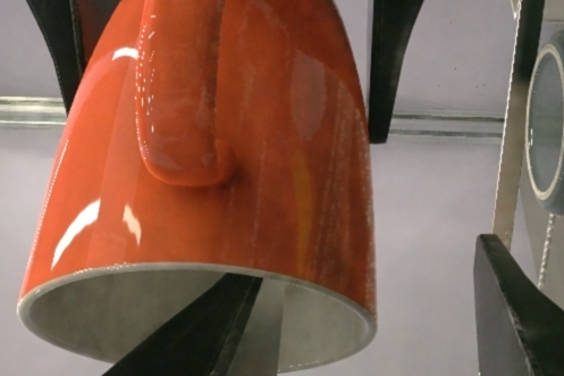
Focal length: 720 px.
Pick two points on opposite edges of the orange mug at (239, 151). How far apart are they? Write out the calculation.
True size ≈ 7.2 cm
Edges: (60, 142), (371, 159)
Size in the image = sqrt((371 - 60)^2 + (159 - 142)^2) = 311 px
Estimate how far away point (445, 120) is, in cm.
90.3
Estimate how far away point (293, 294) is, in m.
0.21
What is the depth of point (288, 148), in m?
0.15
